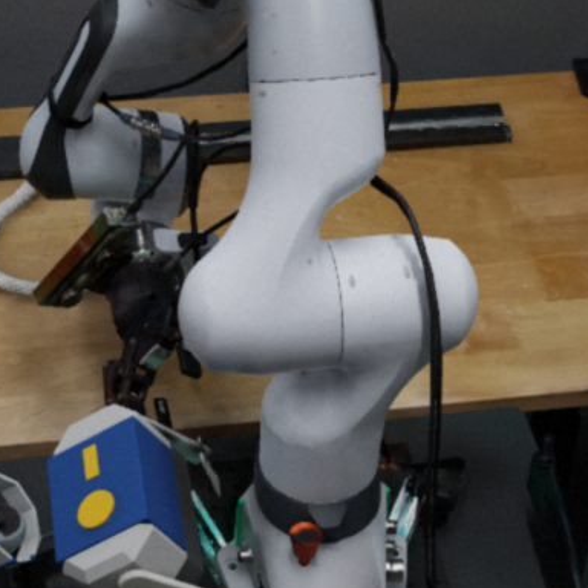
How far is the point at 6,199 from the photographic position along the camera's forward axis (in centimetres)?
222.9

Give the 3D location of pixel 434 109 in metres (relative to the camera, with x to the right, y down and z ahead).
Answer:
(0.183, -0.240, 2.394)

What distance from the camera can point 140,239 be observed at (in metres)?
1.889

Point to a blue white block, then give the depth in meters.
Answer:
[130, 507], 1.591 meters

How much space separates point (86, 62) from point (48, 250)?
18.55 inches

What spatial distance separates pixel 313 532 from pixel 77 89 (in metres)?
0.490

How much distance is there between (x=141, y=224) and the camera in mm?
1906

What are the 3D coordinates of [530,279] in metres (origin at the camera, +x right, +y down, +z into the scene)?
(0.281, -0.017, 2.174)

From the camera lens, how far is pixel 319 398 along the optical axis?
160.7 centimetres

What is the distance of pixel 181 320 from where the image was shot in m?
1.535

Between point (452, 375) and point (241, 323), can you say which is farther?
point (452, 375)

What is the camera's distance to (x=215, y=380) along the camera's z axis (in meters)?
2.033

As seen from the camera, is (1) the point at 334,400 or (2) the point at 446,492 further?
(2) the point at 446,492

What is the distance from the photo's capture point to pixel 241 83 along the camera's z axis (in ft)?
8.543

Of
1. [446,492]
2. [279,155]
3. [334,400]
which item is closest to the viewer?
[279,155]

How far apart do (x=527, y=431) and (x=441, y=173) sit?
1.510 ft

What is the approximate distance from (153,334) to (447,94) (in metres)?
0.771

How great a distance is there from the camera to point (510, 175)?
2321 millimetres

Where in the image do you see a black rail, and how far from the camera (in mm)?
[443,123], 2383 mm
